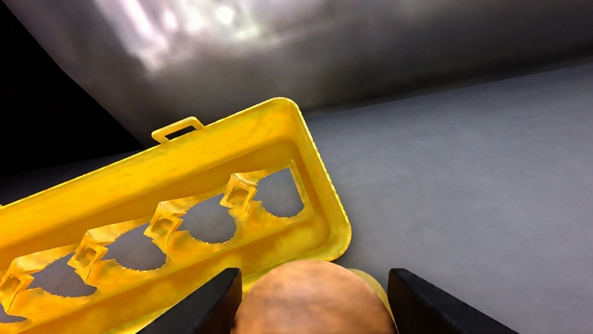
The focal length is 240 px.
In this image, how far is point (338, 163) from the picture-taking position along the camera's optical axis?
0.617 feet

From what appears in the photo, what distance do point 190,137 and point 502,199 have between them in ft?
0.575

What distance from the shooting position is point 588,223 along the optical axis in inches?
4.19

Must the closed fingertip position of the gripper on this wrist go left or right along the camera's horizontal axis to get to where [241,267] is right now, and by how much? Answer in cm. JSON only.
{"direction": "left", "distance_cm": 3.6}

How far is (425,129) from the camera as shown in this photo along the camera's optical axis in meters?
0.187

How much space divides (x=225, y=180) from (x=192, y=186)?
0.077ft

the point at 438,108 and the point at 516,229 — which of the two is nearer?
the point at 516,229

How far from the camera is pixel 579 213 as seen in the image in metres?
0.111

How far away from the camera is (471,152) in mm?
156

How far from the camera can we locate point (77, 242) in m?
0.160

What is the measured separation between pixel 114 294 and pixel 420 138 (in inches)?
8.99

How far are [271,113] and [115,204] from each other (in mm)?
126

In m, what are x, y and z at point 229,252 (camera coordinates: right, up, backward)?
(-0.040, -0.051, -0.142)

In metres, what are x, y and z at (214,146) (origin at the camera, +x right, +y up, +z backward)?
(-0.052, 0.013, -0.151)

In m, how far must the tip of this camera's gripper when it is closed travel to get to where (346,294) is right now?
0.018

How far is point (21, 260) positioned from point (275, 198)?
148 mm

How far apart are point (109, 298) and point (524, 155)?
26.3 centimetres

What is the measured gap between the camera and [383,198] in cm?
15.0

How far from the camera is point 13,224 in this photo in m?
0.152

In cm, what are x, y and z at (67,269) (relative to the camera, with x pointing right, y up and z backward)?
(-18.4, -8.2, -19.2)

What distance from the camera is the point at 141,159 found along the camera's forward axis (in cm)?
14.1

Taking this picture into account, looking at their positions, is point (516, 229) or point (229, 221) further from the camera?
point (229, 221)

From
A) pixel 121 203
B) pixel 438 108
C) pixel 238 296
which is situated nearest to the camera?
pixel 238 296

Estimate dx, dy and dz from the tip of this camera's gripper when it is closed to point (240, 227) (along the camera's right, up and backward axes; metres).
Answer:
(-0.036, 0.001, -0.061)

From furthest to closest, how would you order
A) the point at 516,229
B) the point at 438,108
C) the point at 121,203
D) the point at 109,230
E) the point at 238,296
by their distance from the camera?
the point at 438,108, the point at 121,203, the point at 109,230, the point at 516,229, the point at 238,296

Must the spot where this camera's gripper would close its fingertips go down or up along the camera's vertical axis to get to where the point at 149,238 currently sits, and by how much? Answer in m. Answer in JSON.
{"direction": "down", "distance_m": 0.022}

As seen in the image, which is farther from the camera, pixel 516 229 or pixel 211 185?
pixel 211 185
